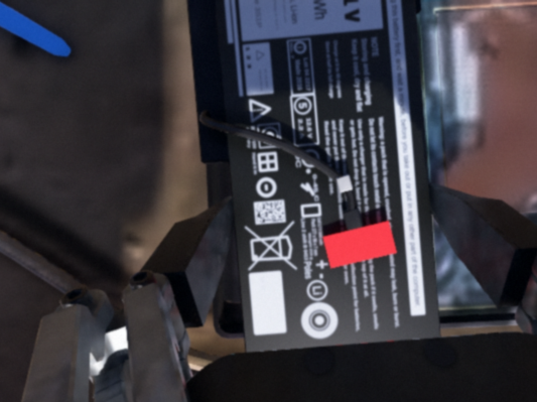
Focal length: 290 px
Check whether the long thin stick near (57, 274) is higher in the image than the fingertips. No
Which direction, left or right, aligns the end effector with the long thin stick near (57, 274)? Left
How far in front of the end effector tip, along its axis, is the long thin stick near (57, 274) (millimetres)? 11 mm
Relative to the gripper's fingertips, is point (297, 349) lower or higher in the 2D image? Lower
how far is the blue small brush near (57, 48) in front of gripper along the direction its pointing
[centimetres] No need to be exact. 8 cm
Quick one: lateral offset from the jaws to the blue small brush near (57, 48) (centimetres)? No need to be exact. 16 cm left
